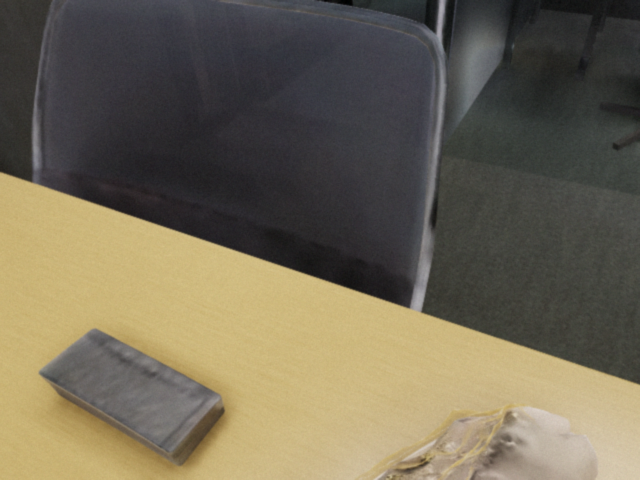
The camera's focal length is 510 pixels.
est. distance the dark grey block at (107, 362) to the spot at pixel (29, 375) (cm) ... 8.7
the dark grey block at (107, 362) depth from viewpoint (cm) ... 35.6
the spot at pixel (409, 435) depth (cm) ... 33.9
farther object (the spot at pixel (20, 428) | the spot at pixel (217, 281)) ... spot at pixel (217, 281)
